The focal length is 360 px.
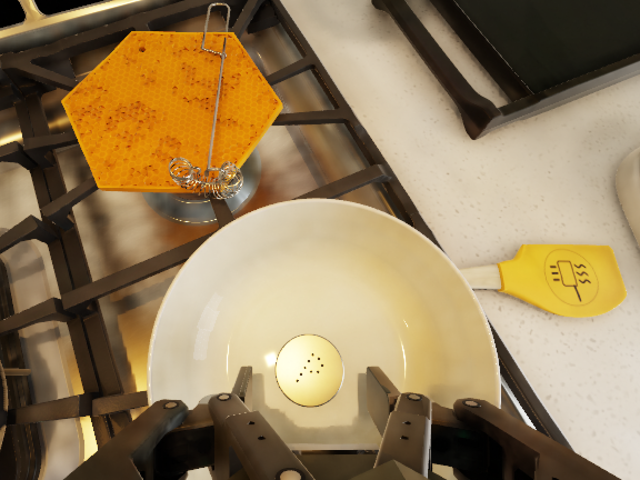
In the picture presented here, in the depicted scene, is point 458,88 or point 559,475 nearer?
point 559,475

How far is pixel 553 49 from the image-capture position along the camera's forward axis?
0.404m

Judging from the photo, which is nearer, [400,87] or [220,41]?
[220,41]

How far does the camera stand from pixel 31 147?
27.8cm

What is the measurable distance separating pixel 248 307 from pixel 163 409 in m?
0.131

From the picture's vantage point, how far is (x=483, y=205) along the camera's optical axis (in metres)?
0.355

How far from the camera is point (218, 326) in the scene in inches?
9.47

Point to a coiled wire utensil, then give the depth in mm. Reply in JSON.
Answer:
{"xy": [227, 176], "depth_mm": 247}

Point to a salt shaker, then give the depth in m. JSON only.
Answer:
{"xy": [298, 360], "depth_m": 0.164}

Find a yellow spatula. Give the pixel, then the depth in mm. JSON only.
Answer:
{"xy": [556, 278], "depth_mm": 321}

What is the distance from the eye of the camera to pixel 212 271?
22.2 centimetres

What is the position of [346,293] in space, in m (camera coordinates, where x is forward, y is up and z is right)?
(0.262, -0.039, 0.018)

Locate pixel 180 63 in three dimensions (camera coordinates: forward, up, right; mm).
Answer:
(318, 163, -130)

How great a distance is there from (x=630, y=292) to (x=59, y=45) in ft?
1.854

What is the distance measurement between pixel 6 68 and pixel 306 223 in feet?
1.074

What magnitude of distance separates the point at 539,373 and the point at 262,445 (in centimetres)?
28.7

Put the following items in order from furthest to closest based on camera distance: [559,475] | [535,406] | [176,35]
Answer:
1. [176,35]
2. [535,406]
3. [559,475]

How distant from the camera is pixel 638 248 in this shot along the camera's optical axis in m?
0.355

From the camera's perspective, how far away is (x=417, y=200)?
0.349 m

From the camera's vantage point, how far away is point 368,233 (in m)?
0.236
